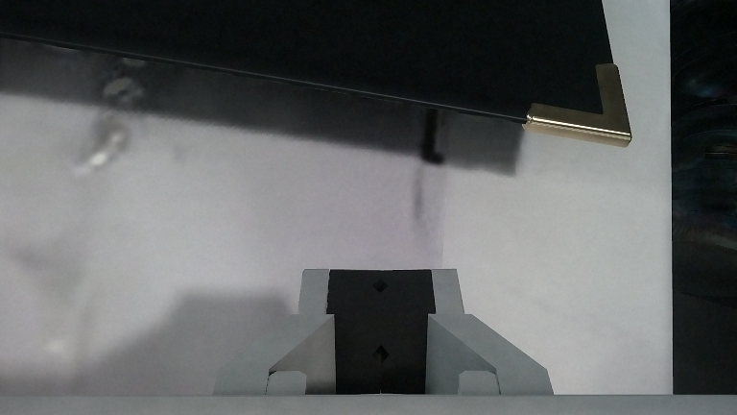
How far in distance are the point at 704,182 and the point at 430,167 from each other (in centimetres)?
31.3

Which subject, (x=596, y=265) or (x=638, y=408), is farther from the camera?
(x=596, y=265)

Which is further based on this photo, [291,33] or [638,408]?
[291,33]

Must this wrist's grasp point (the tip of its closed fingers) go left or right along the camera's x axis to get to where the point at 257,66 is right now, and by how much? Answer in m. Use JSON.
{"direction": "left", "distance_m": 0.029}

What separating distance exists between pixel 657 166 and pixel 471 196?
0.064 m

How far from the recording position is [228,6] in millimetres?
225

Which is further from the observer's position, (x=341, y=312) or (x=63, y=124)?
(x=63, y=124)

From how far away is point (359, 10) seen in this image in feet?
0.767

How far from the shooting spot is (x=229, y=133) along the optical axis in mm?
266

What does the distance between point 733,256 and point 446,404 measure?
452 millimetres

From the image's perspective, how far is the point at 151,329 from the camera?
0.246 metres

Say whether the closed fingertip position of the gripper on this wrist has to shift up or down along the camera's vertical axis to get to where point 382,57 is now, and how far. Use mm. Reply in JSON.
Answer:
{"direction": "up", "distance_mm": 56}

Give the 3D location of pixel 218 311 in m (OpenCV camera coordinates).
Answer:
(-0.043, 0.030, 0.250)

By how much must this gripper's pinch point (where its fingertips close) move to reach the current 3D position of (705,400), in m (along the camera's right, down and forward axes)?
(0.043, 0.009, -0.054)

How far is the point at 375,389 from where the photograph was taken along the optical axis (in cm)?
15.7

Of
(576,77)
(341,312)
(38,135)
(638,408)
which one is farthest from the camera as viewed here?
(38,135)

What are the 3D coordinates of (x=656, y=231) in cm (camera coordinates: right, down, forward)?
(9.2, 0.8, 27.8)

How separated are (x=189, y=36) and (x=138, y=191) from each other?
0.061m

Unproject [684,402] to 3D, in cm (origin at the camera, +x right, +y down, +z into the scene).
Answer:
(4.2, 2.6, 11.6)

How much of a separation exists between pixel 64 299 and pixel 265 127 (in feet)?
0.254

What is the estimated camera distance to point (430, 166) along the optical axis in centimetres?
27.3

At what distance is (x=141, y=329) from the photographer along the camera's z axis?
24.6cm

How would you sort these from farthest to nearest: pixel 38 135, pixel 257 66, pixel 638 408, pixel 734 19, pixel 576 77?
pixel 734 19
pixel 38 135
pixel 576 77
pixel 257 66
pixel 638 408

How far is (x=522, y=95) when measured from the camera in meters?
0.225

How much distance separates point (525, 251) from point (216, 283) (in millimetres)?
95

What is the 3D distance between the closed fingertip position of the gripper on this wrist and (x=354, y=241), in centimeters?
9.2

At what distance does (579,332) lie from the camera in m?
0.265
